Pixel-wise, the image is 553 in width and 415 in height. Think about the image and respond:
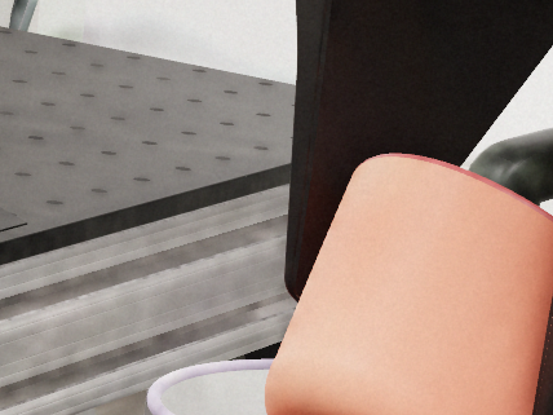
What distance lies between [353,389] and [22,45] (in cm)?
82.6

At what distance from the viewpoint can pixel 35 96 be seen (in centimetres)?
132.7

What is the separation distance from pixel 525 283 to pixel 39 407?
56.3cm

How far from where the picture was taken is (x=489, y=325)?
598mm

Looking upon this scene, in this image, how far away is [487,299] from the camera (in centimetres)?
59.9

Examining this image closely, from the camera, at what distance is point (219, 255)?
4.049 ft

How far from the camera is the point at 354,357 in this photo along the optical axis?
1.972 ft

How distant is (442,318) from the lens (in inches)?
23.58

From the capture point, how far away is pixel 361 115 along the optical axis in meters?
0.638

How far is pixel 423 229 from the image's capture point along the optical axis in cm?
60.5

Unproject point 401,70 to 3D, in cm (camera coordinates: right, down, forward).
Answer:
(1.9, -2.1, 64.1)

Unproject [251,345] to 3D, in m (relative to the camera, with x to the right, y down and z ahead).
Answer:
(-0.008, 0.042, 1.265)
